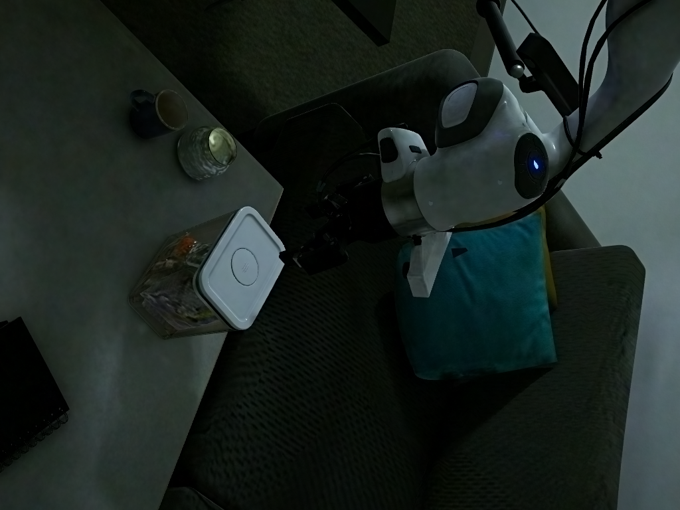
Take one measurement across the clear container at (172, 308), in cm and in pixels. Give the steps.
Physical size ≈ 15.5 cm
Opposite edges: (182, 231), (183, 337)
Size in pixels = sqrt((183 - 182)^2 + (337 - 231)^2) = 106 px
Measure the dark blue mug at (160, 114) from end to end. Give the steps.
Physical size ≈ 8.4 cm
Opposite edges: (129, 114), (188, 114)
Size in pixels = 188 - 129 = 59 px
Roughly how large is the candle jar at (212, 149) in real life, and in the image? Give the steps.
Physical size ≈ 9.1 cm
Opposite edges: (179, 162), (234, 141)
Size in pixels = sqrt((234 - 179)^2 + (162 - 141)^2) = 59 px
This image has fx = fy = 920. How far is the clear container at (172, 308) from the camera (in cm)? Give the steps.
Distance from the camera = focal length * physical size / size in pixels = 920 * 15.5 / 106 = 134.5 cm
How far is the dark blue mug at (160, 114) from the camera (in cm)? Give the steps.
Distance from the camera = focal length * physical size / size in pixels = 920 * 8.4 / 59 = 131.0 cm
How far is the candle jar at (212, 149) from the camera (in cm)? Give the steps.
Distance from the camera = focal length * physical size / size in pixels = 920 * 9.1 / 59 = 141.9 cm
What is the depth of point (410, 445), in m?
1.76
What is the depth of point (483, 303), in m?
1.71
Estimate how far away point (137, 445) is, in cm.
124.2
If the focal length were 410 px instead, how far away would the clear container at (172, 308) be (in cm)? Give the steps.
Distance from the camera = focal length * physical size / size in pixels = 410 * 15.5 / 106 = 60.0 cm
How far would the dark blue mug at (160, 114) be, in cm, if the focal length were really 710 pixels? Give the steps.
Distance from the camera = focal length * physical size / size in pixels = 710 * 8.4 / 59 = 101.1 cm
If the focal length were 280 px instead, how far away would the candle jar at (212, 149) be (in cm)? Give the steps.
Distance from the camera = focal length * physical size / size in pixels = 280 * 9.1 / 59 = 43.2 cm
